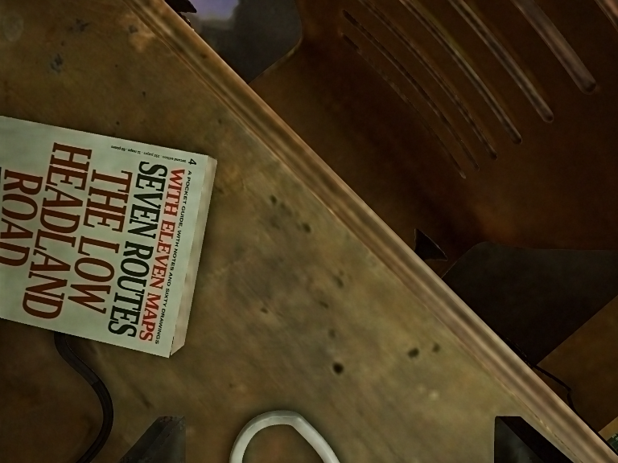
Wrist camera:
Of the white paperback book seen at (67,263) and the point at (443,165), the one nearer the lens is the white paperback book seen at (67,263).
The camera sees the point at (578,190) at a depth of 28.5 centimetres.
The distance between the lens and the point at (544,458) is 9.7 centimetres.
